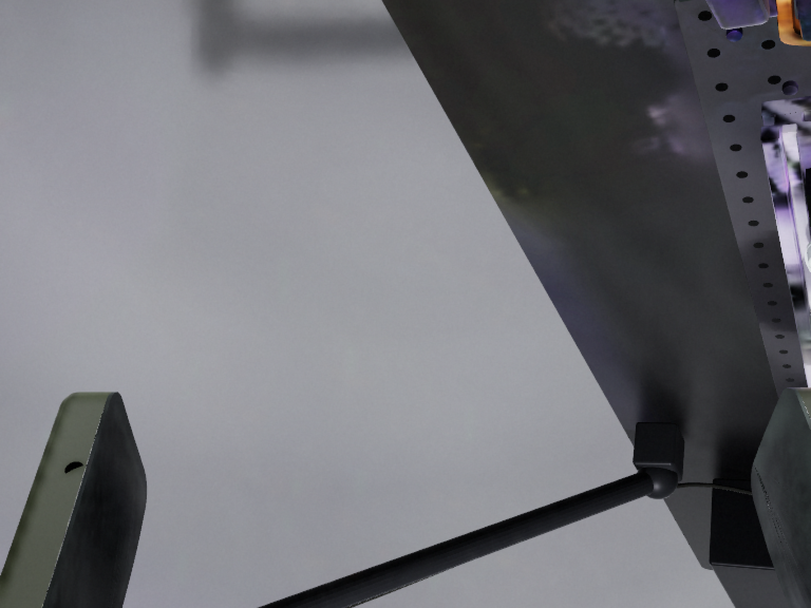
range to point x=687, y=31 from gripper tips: 0.370 meters
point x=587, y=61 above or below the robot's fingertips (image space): above
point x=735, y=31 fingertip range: 0.363 meters
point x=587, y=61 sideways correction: right by 0.092 meters
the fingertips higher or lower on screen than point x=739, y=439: higher
